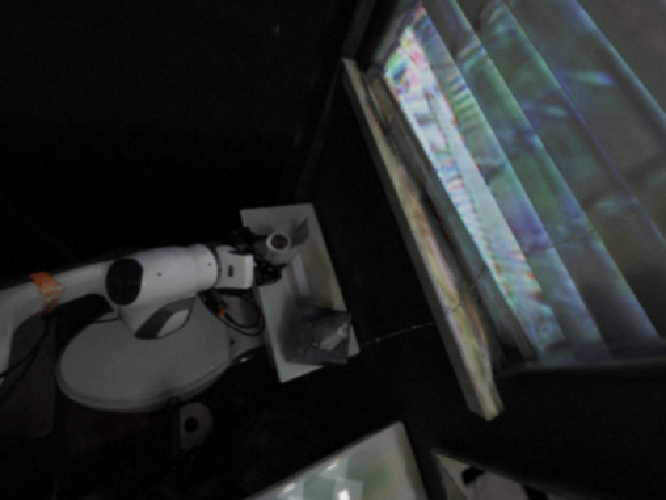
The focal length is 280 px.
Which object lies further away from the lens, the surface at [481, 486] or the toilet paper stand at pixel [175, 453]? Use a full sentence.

In terms of distance to the camera, between the surface at [481, 486] and the toilet paper stand at pixel [175, 453] the larger belongs to the toilet paper stand at pixel [175, 453].

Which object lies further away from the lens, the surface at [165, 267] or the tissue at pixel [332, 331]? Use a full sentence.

In terms of distance to the camera, between the surface at [165, 267] and the tissue at pixel [332, 331] the larger belongs to the tissue at pixel [332, 331].

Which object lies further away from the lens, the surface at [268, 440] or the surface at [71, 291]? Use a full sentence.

In terms of distance to the camera, between the surface at [268, 440] and the surface at [71, 291] the larger belongs to the surface at [268, 440].

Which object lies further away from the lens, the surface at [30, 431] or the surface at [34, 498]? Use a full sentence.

In terms of distance to the camera, between the surface at [30, 431] and the surface at [34, 498] the larger belongs to the surface at [30, 431].

